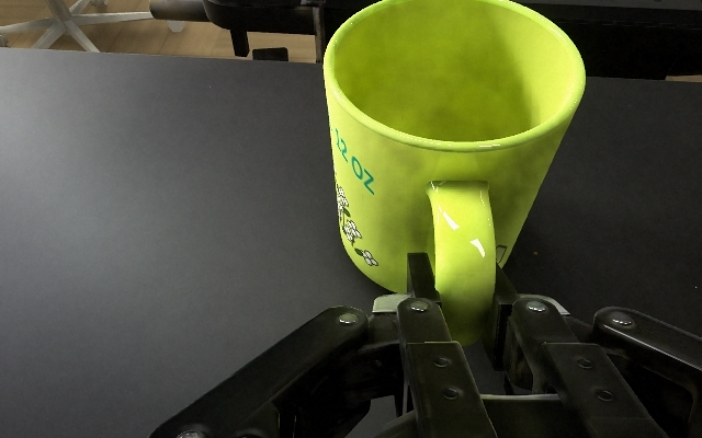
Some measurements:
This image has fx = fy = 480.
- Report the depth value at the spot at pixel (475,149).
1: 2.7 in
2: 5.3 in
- 2: 5.3 in
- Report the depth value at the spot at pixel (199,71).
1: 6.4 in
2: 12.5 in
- 2: 12.5 in
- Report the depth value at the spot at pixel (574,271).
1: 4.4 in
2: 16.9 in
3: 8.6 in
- 3: 8.6 in
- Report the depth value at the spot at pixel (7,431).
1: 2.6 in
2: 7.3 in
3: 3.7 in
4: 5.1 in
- 2: 7.3 in
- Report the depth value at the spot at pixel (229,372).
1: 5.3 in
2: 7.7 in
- 2: 7.7 in
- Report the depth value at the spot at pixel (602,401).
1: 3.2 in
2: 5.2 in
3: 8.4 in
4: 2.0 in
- 1: 3.2 in
